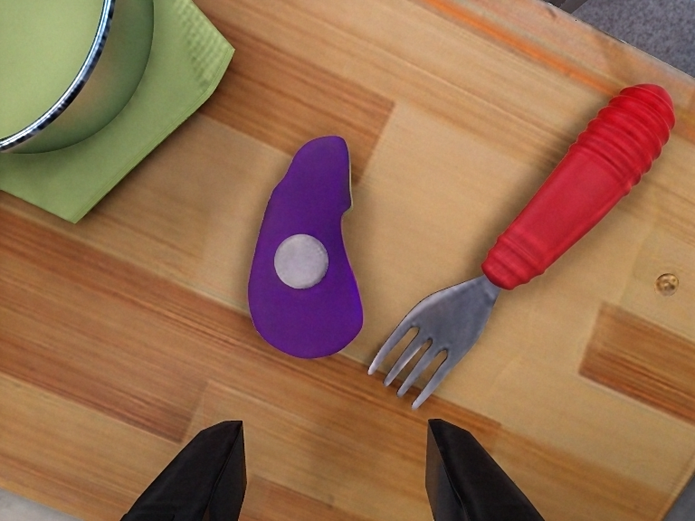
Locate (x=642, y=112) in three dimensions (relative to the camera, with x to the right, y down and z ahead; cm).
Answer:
(8.8, -4.4, 11.5)

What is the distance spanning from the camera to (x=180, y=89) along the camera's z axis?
117 millimetres

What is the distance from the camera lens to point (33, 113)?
0.118m

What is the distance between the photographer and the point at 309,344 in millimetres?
119

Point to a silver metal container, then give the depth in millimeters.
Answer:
(107,90), 105 millimeters

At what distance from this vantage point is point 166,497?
0.083 metres

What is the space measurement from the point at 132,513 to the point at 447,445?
7.3 cm

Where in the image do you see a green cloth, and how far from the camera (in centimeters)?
(194, 54), 11.6 centimeters

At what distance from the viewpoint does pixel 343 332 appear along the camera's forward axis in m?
0.118

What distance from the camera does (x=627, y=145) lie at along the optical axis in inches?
4.52

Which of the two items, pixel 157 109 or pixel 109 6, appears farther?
pixel 157 109

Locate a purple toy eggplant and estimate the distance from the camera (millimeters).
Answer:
[291,288], 120 millimeters

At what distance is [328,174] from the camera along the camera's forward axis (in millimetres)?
120

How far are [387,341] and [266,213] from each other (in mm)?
62

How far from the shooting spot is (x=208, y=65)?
4.57 inches

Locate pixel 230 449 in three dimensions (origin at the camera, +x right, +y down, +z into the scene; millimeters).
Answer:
(-30, 49, 99)

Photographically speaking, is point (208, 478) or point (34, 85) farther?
point (34, 85)

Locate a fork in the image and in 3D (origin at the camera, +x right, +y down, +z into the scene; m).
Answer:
[629,144], at (0.084, -0.035, 0.115)

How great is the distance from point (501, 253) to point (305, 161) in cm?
7.0

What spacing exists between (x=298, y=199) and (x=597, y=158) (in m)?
0.092
